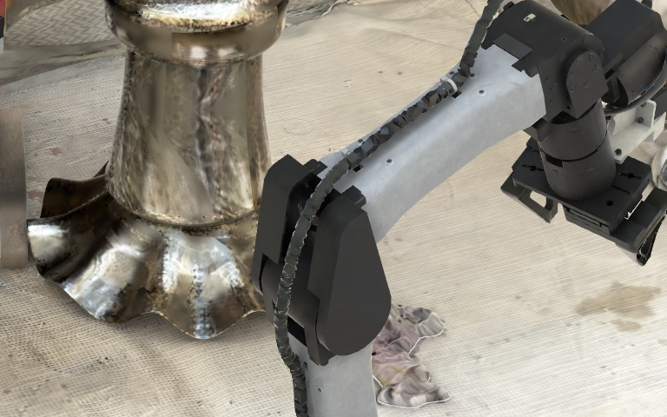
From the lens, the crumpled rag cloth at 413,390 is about 1.9 metres away.
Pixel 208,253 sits 2.0 metres from the camera.
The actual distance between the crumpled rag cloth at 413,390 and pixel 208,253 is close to 0.3 metres.
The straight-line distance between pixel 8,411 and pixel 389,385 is 0.4 metres.
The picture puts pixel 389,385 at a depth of 1.9 metres.
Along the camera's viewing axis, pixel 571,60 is 1.4 metres out.
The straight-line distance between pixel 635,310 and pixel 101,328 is 0.6 metres.
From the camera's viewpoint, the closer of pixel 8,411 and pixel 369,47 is pixel 8,411.
